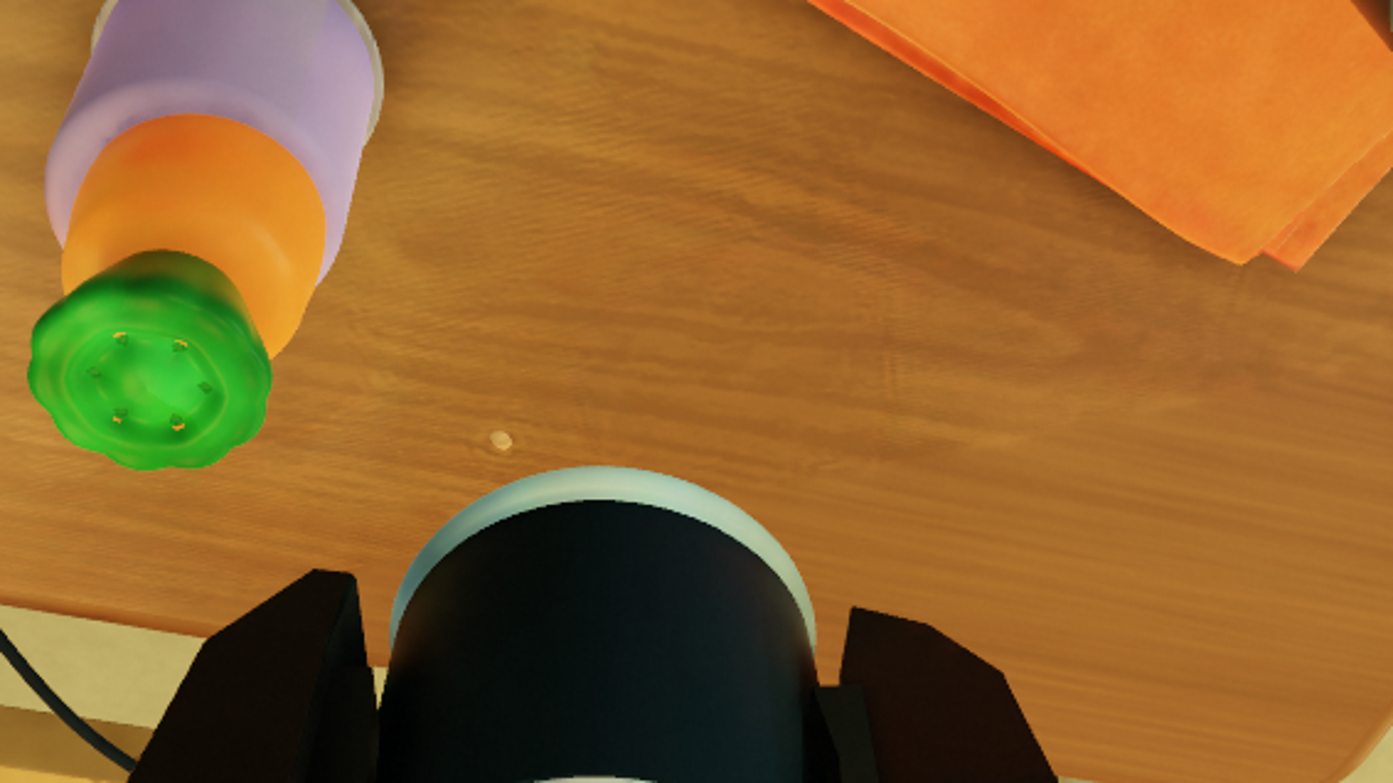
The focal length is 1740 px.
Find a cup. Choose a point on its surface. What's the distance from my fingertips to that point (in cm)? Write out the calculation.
Where the fingertips would meet: at (600, 707), depth ≈ 12.6 cm
Cup: at (180, 55), depth ≈ 25.7 cm
Ahead = object depth - fingertip depth = 25.7 - 12.6 = 13.1 cm
Right of the fingertips ≈ -6.2 cm
Down from the fingertips ≈ -6.5 cm
Straight-line distance = √(ahead² + right² + down²) = √(13.1² + (-6.2)² + (-6.5)²) = 15.9 cm
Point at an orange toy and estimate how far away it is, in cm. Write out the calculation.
Position in the image: (279, 252)
Edges: (81, 186), (322, 260)
Size in pixels = √((322 - 81)² + (260 - 186)²) = 252 px
Actual size ≈ 3.5 cm
Depth = focal length × actual size / size in pixels = 1740 × 3.5 / 252 = 24.2 cm
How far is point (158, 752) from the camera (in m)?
0.10
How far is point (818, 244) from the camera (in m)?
0.32
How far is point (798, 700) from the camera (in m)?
0.11
